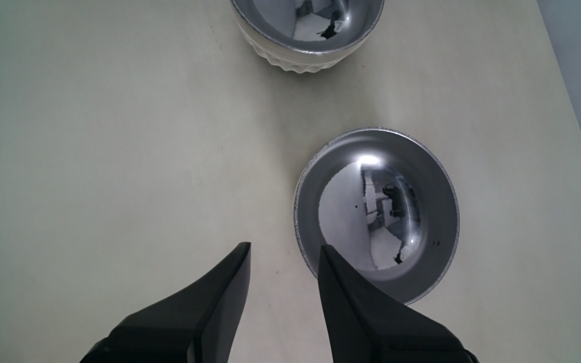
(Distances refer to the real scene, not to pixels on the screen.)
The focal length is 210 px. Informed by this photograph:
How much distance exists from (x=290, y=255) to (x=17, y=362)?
0.774 ft

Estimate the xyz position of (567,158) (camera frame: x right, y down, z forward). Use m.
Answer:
(0.370, -0.031, 0.286)

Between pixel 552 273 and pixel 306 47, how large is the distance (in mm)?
401

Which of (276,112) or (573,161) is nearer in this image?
(276,112)

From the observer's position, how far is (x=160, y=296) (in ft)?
0.634

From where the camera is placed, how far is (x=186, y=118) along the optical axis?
8.40 inches

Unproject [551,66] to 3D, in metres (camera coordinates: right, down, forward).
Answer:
(0.365, -0.161, 0.299)

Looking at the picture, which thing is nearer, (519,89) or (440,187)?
(440,187)

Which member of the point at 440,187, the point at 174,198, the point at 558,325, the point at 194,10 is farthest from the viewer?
the point at 558,325

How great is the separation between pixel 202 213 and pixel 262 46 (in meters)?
0.158

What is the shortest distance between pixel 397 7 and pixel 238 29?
201mm

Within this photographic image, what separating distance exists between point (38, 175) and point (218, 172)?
0.153 m

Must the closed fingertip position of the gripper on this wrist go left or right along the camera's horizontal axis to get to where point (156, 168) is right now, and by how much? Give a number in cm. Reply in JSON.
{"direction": "left", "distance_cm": 12.5}

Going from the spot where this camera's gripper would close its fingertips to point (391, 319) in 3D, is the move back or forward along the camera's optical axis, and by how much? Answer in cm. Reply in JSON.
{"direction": "back", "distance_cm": 6.1}

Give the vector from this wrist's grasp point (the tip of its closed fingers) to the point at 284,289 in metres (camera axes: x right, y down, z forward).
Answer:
(-0.003, 0.065, 0.093)

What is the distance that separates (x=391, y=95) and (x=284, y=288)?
246 millimetres

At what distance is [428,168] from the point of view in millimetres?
185

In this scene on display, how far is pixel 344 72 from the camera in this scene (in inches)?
9.71

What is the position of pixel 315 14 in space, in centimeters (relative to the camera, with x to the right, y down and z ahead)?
(2.8, -18.4, 23.5)

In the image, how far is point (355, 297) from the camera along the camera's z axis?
68 mm

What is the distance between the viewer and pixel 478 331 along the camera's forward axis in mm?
239

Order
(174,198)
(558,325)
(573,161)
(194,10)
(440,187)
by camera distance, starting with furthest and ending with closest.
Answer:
(573,161) > (558,325) > (194,10) > (174,198) > (440,187)

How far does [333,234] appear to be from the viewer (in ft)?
0.691

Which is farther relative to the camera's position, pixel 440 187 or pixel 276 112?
pixel 276 112

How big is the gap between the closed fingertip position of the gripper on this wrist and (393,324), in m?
0.070

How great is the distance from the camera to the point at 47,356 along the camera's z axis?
176 mm

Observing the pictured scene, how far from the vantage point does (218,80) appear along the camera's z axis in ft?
0.730
